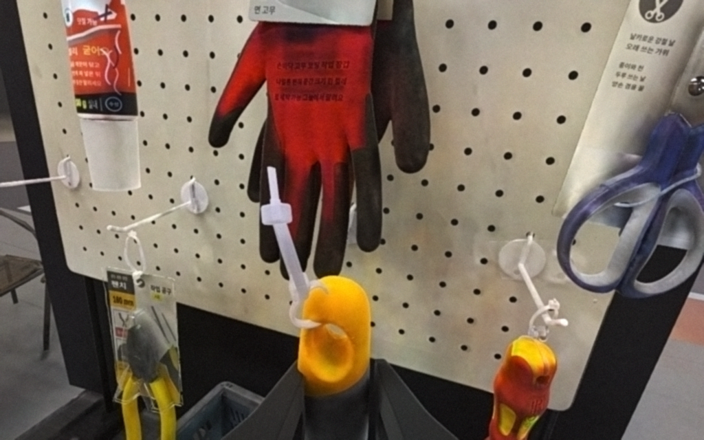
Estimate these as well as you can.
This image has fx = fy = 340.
Which way to the yellow handled pliers @ (138, 368) from the tool tip, left or right? Reply in plain English.
Left, no doubt.
Along the approach direction, how far must the gripper still advance to reach the yellow handled pliers @ (138, 368)? Reply in plain English.
6.4 inches or so.
